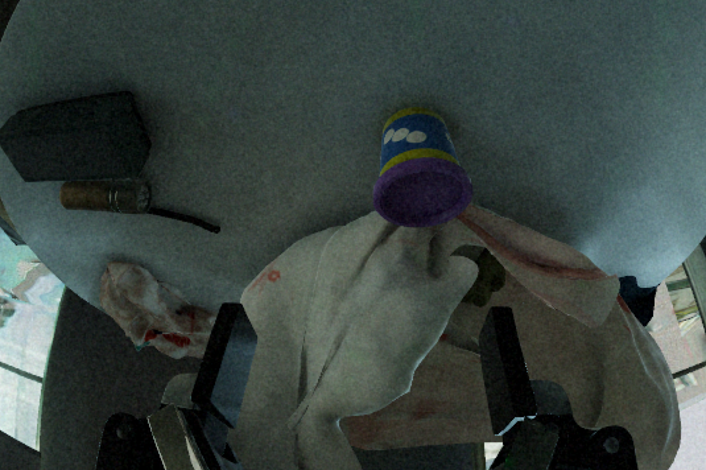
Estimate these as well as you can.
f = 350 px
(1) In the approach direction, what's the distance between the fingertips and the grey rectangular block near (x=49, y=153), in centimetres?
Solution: 6.9 centimetres.
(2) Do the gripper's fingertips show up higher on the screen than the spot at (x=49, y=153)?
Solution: No.
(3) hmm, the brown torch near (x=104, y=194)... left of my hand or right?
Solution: Left.
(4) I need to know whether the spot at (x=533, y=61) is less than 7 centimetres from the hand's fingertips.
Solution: No.
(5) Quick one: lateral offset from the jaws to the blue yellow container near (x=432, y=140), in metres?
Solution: 0.030 metres right.
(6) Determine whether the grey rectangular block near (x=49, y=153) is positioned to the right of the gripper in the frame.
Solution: No.
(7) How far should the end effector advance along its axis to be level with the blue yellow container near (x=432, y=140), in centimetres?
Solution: 8.4 centimetres.
